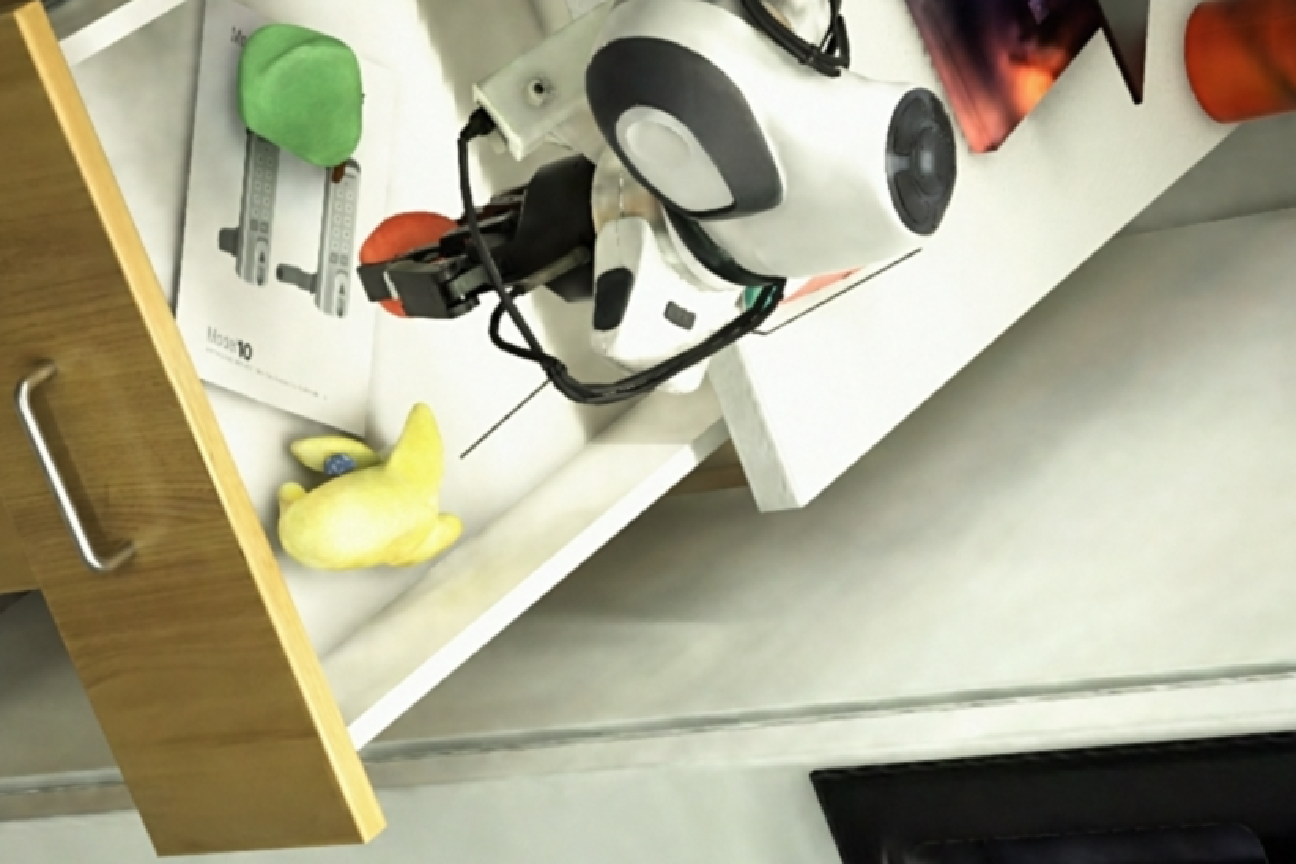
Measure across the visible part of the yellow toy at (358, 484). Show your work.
Physical size ≈ 7.2 cm
Edges: (344, 437), (383, 563)
Size in pixels = √((383 − 344)² + (563 − 437)²) = 132 px
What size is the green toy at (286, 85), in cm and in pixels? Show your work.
Physical size ≈ 7.4 cm
Edges: (238, 61), (362, 123)
Size in pixels = √((362 − 238)² + (123 − 61)²) = 139 px
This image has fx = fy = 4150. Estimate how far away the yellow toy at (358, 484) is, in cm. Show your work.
Depth = focal length × physical size ÷ size in pixels = 4150 × 7.2 ÷ 132 = 226.4 cm
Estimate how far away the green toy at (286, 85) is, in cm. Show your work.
Depth = focal length × physical size ÷ size in pixels = 4150 × 7.4 ÷ 139 = 220.9 cm
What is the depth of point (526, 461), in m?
2.395
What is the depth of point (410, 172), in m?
2.343
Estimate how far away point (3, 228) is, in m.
2.026
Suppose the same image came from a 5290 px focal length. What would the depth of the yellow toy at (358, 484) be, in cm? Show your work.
Depth = focal length × physical size ÷ size in pixels = 5290 × 7.2 ÷ 132 = 288.5 cm
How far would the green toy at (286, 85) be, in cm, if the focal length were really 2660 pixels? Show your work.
Depth = focal length × physical size ÷ size in pixels = 2660 × 7.4 ÷ 139 = 141.6 cm
